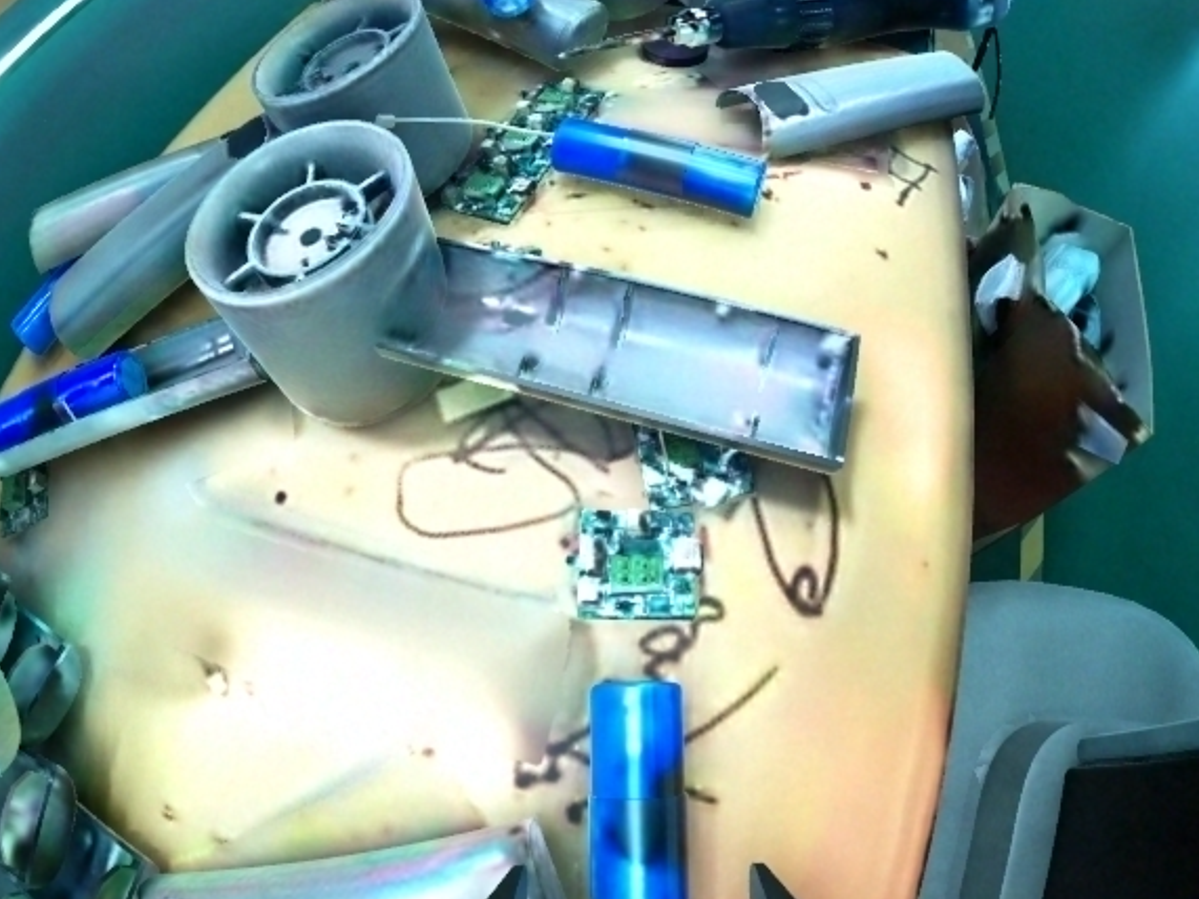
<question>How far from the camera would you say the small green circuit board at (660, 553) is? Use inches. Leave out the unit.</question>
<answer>5.5</answer>
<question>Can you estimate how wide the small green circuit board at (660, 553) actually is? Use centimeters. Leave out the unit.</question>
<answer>2.9</answer>
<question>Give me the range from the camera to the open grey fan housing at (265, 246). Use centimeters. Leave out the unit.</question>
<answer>13.2</answer>
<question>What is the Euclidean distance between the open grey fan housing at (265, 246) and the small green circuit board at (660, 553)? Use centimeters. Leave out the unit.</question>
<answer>11.5</answer>
